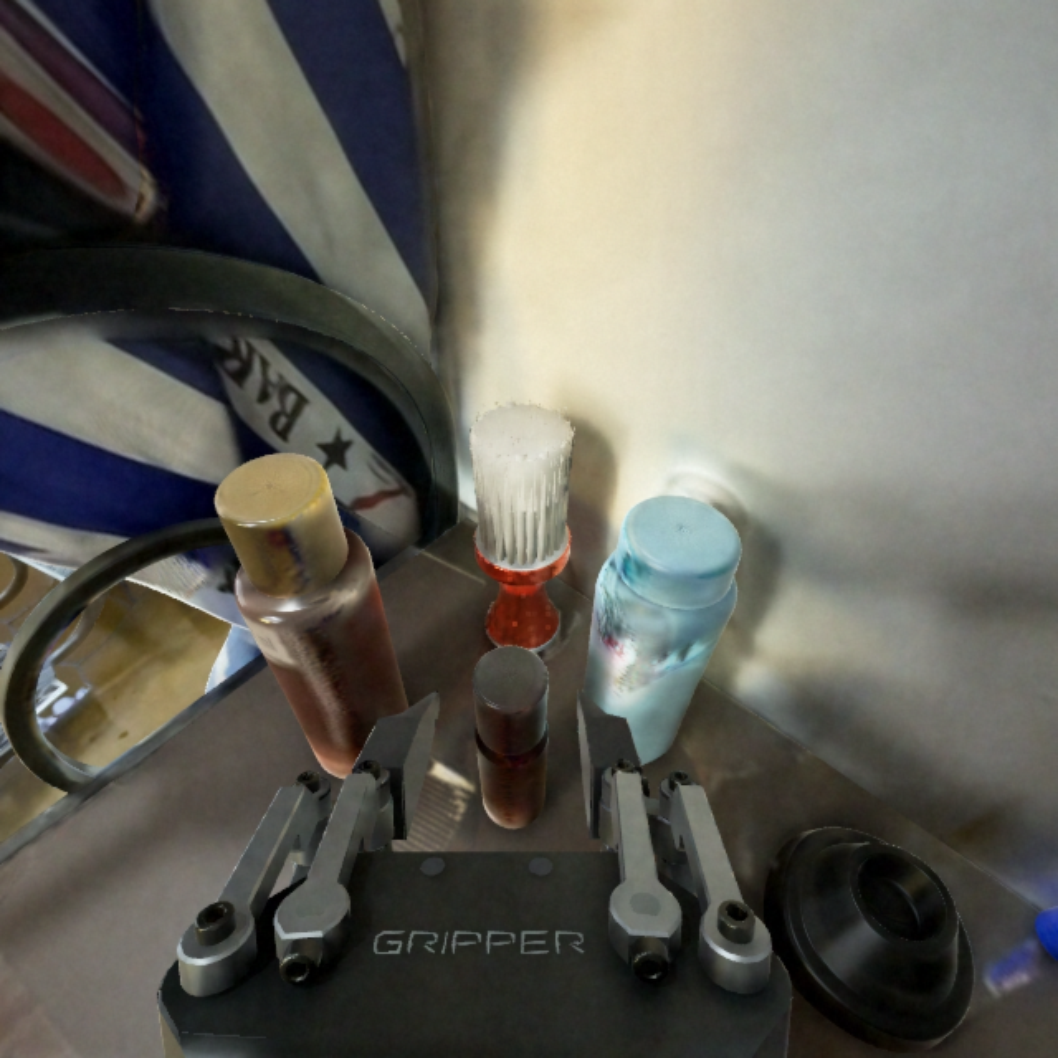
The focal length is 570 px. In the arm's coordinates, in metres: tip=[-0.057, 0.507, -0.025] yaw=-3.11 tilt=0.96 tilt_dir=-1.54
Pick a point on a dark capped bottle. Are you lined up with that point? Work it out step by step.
Dark capped bottle: pixel (514, 777)
Spot straight below the gripper: (507, 705)
Error right in the image ≈ 0.003 m
Error up in the image ≈ -0.004 m
Image right, in the arm's axes = (cos(yaw), sin(yaw)) = (cos(-3.11), sin(-3.11)) = (-1.000, -0.032)
Image up, in the arm's axes = (-sin(yaw), cos(yaw)) = (0.032, -1.000)
Move = error right * image right + error up * image up = 0.003 * (-1.000, -0.032) + (-0.004) * (0.032, -1.000) = (-0.003, 0.004) m
New position = tip + move = (-0.057, 0.507) + (-0.003, 0.004) = (-0.060, 0.511) m
Length of the move = sqrt((-0.003)^2 + 0.004^2) = 0.005 m
Lined up (within 0.02 m)? 0.005 < 0.02, so yes
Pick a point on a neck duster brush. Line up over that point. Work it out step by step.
Neck duster brush: pixel (508, 539)
Spot straight below the gripper: (507, 705)
Error right in the image ≈ -0.003 m
Error up in the image ≈ 0.098 m
Image right, in the arm's axes = (cos(yaw), sin(yaw)) = (cos(-3.11), sin(-3.11)) = (-1.000, -0.032)
Image up, in the arm's axes = (-sin(yaw), cos(yaw)) = (0.032, -1.000)
Move = error right * image right + error up * image up = -0.003 * (-1.000, -0.032) + 0.098 * (0.032, -1.000) = (0.006, -0.098) m
New position = tip + move = (-0.057, 0.507) + (0.006, -0.098) = (-0.051, 0.409) m
Length of the move = sqrt(0.006^2 + (-0.098)^2) = 0.098 m
Lined up already (within 0.02 m)? 0.098 >= 0.02, so no
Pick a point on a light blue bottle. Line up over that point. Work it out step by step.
Light blue bottle: pixel (670, 653)
Spot straight below the gripper: (507, 705)
Error right in the image ≈ 0.065 m
Error up in the image ≈ 0.025 m
Image right, in the arm's axes = (cos(yaw), sin(yaw)) = (cos(-3.11), sin(-3.11)) = (-1.000, -0.032)
Image up, in the arm's axes = (-sin(yaw), cos(yaw)) = (0.032, -1.000)
Move = error right * image right + error up * image up = 0.065 * (-1.000, -0.032) + 0.025 * (0.032, -1.000) = (-0.064, -0.027) m
New position = tip + move = (-0.057, 0.507) + (-0.064, -0.027) = (-0.121, 0.480) m
Length of the move = sqrt((-0.064)^2 + (-0.027)^2) = 0.069 m
Lined up already (within 0.02 m)? 0.069 >= 0.02, so no
